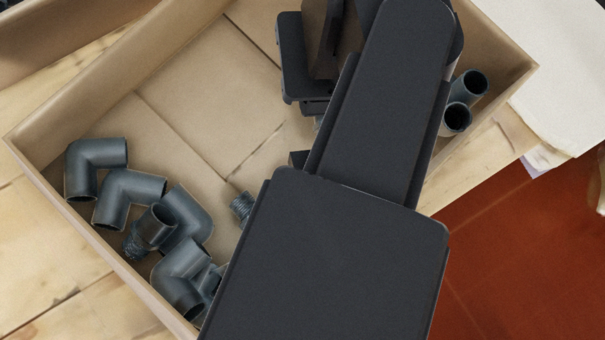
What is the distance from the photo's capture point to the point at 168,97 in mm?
720

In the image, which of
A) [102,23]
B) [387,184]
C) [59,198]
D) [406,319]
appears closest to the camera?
[406,319]

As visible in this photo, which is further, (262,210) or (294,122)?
(294,122)

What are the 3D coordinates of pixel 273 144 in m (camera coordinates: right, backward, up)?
(-0.024, -0.726, 0.021)

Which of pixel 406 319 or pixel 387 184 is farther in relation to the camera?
pixel 387 184

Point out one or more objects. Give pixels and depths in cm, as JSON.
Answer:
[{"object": "gray elbow", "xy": [109, 205], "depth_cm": 66.3}, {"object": "gray adapter", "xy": [159, 221], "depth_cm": 64.8}]

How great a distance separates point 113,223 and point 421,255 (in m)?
0.35

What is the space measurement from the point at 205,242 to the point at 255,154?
8.4 centimetres

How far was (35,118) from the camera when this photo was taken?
598mm

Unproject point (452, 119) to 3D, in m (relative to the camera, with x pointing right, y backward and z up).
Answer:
(0.126, -0.744, 0.042)

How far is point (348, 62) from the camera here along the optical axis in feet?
1.52

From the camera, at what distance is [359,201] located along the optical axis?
1.235 feet

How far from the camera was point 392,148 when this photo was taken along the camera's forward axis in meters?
0.42

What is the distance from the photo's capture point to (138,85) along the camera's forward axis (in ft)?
2.34

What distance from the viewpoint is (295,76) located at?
60.0 centimetres

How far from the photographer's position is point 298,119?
735 mm

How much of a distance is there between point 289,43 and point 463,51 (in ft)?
0.58

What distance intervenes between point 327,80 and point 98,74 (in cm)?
16.3
